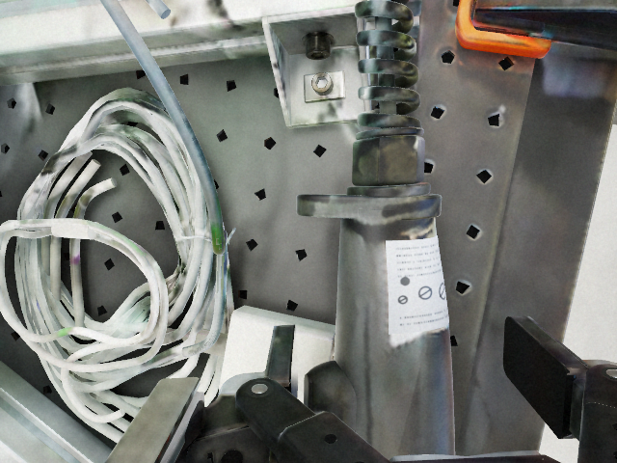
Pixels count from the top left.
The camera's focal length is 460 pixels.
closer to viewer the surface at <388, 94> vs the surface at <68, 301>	the surface at <388, 94>
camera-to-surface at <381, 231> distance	16cm
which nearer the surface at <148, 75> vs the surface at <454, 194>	the surface at <148, 75>
